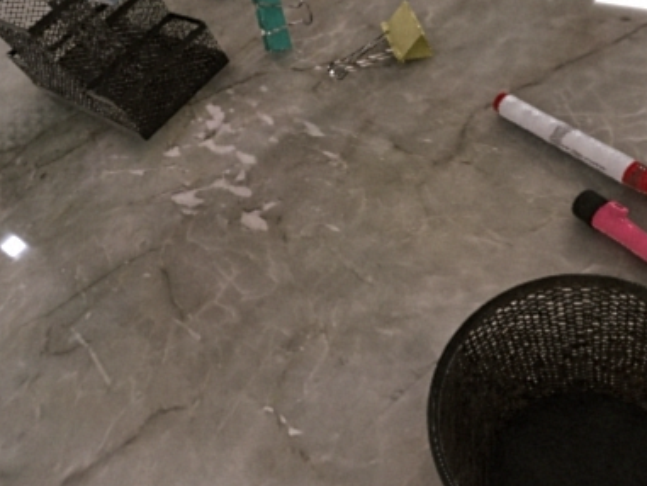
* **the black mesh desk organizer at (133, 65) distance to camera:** 52.7 centimeters
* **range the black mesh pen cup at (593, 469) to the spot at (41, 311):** 36.9 centimeters
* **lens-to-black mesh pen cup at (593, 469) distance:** 22.4 centimeters
